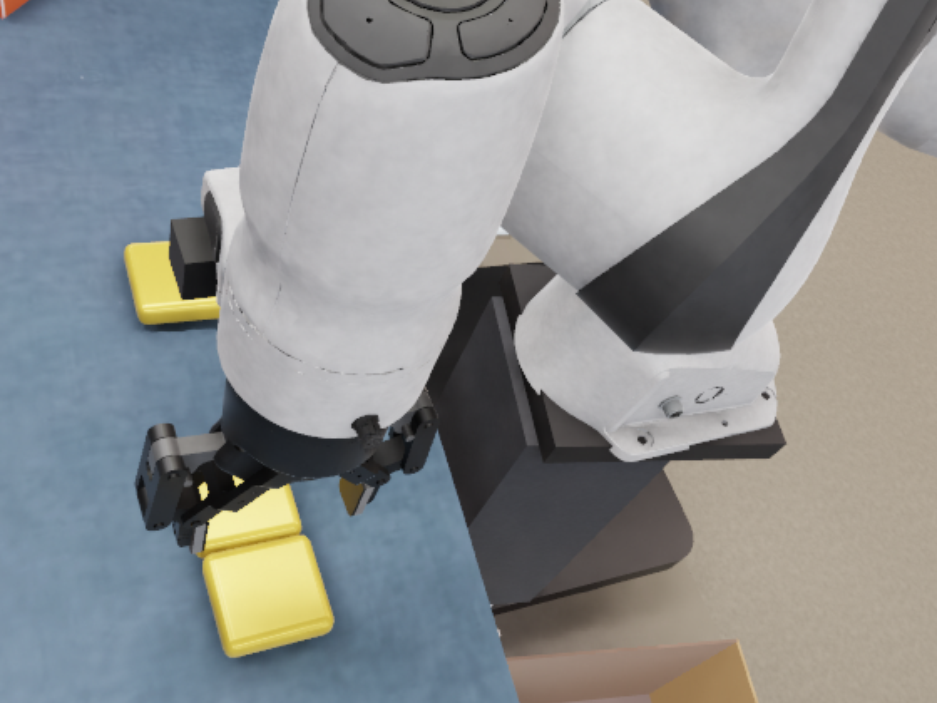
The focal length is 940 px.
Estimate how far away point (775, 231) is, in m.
0.300
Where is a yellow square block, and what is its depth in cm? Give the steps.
Location: (256, 586)
Opposite edges: (212, 608), (322, 579)
Apparent span = √((322 − 212)² + (608 − 579)²) = 114 px
Actual span ≈ 6.7 cm
Depth = focal length × actual span / apparent span = 940 × 6.7 / 114 = 55.2 cm
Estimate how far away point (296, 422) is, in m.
0.358
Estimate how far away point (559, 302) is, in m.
0.677
